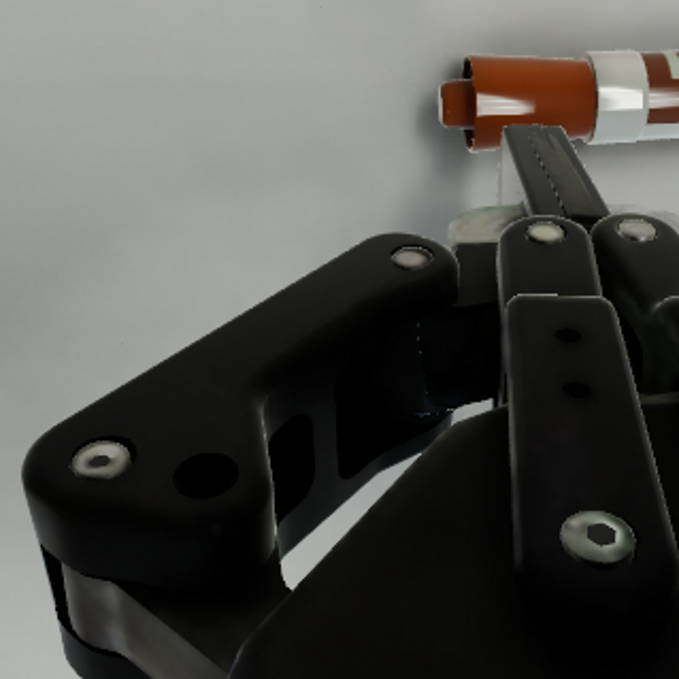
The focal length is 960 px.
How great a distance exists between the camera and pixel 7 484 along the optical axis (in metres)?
0.250

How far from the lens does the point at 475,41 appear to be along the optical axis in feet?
0.611

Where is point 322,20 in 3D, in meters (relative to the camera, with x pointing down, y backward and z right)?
(-0.063, -0.183, -0.003)

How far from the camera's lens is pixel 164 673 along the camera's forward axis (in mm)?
91

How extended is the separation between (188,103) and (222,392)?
11.0 centimetres

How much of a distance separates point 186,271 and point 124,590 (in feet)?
0.433

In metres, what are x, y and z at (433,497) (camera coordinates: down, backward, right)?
(0.014, -0.089, 0.009)

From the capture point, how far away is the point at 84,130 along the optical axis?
0.644 ft

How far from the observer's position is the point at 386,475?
251 mm

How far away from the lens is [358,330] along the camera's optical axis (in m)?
0.111

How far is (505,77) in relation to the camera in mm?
175

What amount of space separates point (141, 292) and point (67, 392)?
34mm

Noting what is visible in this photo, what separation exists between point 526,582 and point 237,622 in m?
0.026

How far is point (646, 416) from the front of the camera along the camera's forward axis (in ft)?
0.321

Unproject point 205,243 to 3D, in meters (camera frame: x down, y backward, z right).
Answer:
(-0.021, -0.212, -0.029)

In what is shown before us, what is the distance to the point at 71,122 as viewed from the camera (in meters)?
0.195
